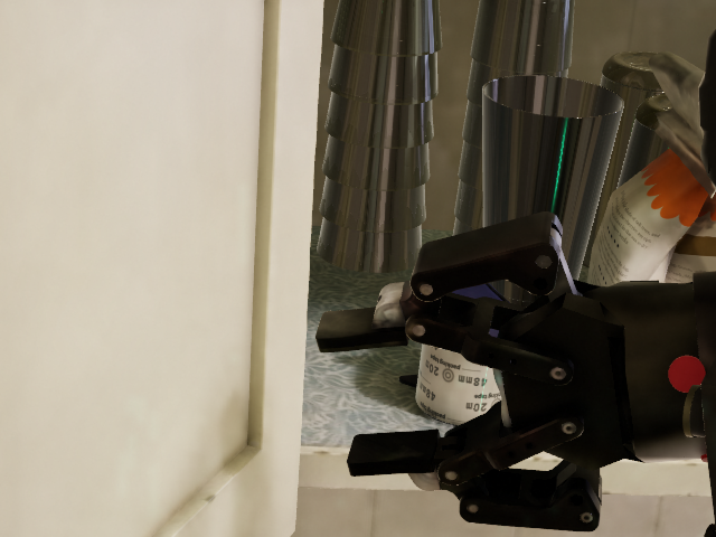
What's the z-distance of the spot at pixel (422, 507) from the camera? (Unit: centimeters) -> About 114.6 centimeters.
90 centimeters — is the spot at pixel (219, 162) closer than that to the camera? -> yes
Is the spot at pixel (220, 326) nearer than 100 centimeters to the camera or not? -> yes
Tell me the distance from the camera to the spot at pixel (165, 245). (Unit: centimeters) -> Maybe 58.2 centimeters.
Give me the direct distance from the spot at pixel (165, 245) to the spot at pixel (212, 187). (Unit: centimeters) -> I'd say 3.8 centimeters.
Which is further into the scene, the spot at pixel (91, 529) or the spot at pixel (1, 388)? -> Looks like the spot at pixel (91, 529).
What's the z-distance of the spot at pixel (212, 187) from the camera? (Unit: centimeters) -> I'd say 60.9 centimeters.
